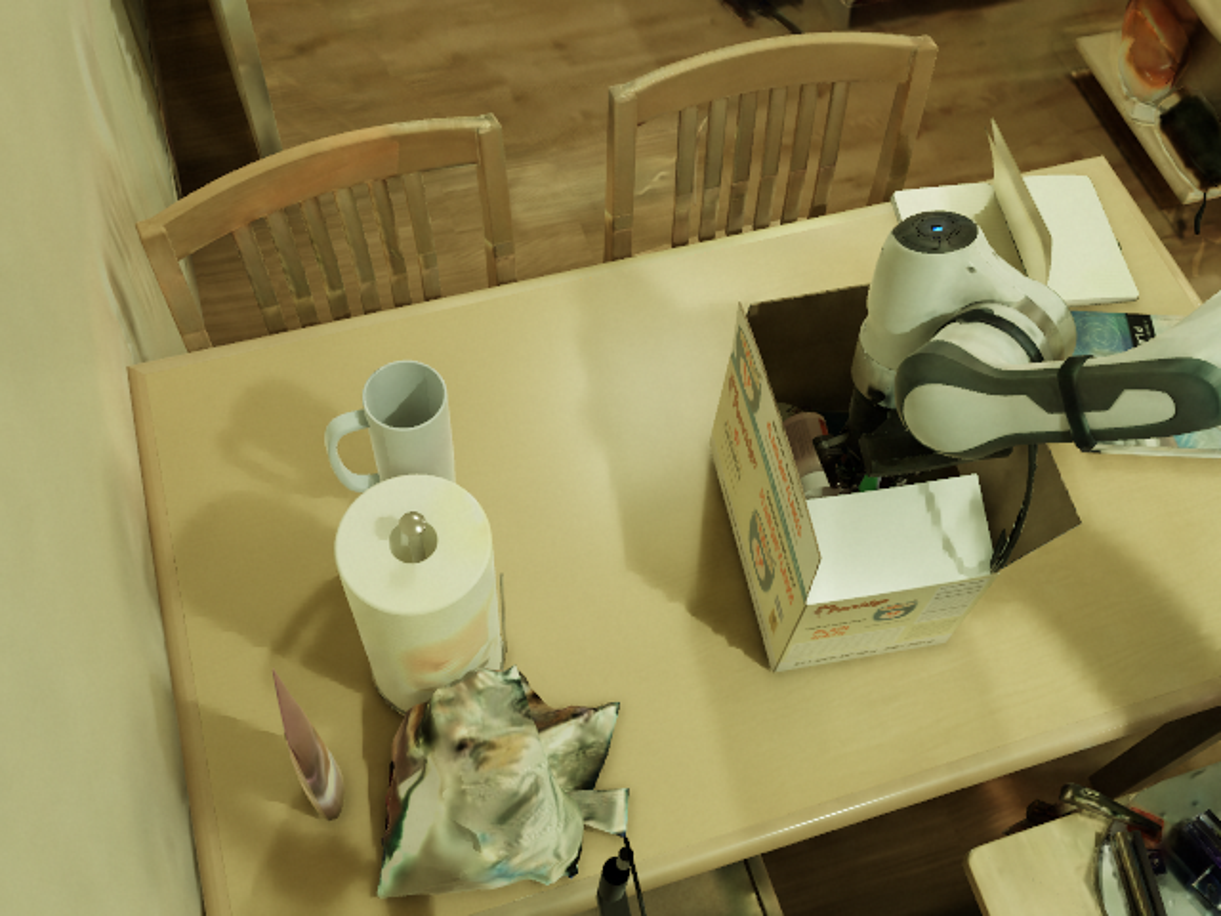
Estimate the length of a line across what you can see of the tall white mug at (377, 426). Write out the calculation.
True size: about 12.3 cm
Opposite edges: (324, 432), (449, 419)
Size in the image = sqrt((449 - 324)^2 + (432 - 419)^2) = 126 px
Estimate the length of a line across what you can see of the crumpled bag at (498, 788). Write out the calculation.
True size: about 20.4 cm
Opposite edges: (488, 668), (507, 885)
Size in the image = sqrt((507 - 488)^2 + (885 - 668)^2) = 218 px
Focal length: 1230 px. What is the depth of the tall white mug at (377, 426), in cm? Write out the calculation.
Depth = focal length * true size / size in the image = 1230 * 12.3 / 126 = 120.1 cm
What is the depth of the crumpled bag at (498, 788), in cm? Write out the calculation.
Depth = focal length * true size / size in the image = 1230 * 20.4 / 218 = 115.1 cm
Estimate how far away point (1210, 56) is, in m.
2.638
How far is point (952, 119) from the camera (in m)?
2.839
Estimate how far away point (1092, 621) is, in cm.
138.5
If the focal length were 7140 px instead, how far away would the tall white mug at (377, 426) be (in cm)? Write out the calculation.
Depth = focal length * true size / size in the image = 7140 * 12.3 / 126 = 697.0 cm
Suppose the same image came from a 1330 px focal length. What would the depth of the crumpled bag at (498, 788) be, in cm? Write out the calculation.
Depth = focal length * true size / size in the image = 1330 * 20.4 / 218 = 124.5 cm
